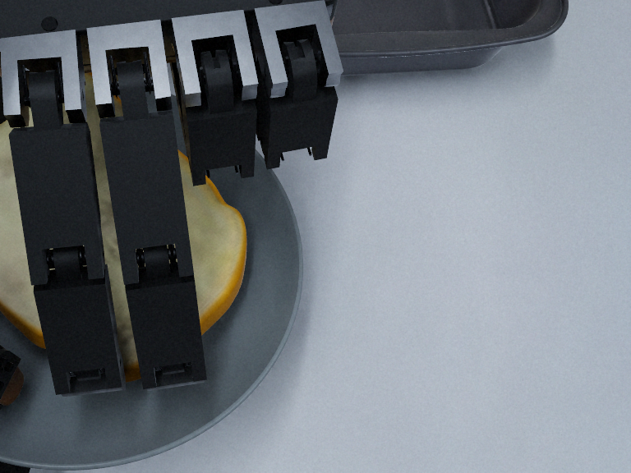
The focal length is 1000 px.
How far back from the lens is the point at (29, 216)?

13.4 inches

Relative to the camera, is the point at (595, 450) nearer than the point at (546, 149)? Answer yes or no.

Yes

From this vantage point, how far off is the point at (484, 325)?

23.1 inches

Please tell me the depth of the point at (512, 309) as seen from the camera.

23.4 inches

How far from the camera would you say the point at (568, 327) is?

23.4 inches

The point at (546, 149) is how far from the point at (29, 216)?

15.9 inches

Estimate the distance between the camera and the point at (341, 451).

21.2 inches

